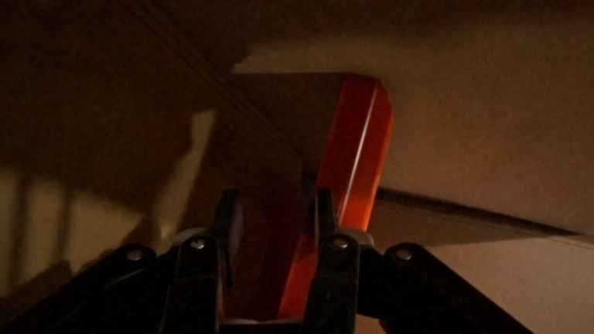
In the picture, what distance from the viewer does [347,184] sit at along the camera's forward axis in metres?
0.181

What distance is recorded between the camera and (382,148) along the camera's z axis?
200mm

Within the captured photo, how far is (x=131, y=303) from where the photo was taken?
0.415 feet

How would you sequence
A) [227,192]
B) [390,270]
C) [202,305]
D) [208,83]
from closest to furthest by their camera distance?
[202,305] < [390,270] < [227,192] < [208,83]

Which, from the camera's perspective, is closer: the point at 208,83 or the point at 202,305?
the point at 202,305

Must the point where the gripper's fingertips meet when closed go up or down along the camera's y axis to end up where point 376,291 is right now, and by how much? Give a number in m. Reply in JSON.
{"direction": "down", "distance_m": 0.019}

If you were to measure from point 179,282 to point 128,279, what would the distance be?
0.068ft

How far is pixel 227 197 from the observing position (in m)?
0.164

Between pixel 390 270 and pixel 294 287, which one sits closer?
pixel 390 270

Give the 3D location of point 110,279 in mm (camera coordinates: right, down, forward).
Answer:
(-51, 30, 116)

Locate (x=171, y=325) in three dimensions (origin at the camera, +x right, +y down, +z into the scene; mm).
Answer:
(-28, 35, 94)

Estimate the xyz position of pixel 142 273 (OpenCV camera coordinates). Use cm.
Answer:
(-4.4, 3.0, 12.2)

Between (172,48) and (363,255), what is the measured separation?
0.126 meters

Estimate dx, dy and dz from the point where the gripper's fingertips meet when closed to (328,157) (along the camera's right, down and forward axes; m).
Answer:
(0.022, -0.022, 0.007)

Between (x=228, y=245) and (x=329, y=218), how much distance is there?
36 millimetres

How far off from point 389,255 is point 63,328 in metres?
0.087

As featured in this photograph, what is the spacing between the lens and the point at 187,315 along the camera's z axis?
9.6 cm

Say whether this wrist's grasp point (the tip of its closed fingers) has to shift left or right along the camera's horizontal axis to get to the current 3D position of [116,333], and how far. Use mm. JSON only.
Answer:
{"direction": "left", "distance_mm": 45}

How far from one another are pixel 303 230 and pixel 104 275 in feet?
0.267

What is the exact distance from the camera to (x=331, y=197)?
16.5 cm

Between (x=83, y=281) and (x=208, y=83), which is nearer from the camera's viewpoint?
(x=83, y=281)

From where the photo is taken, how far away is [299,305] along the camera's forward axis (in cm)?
16.9

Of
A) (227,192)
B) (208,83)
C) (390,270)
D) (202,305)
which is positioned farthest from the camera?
(208,83)

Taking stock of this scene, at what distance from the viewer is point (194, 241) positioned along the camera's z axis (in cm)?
13.1

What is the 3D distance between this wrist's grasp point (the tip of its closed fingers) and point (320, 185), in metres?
0.021

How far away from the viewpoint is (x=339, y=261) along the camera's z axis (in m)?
0.123
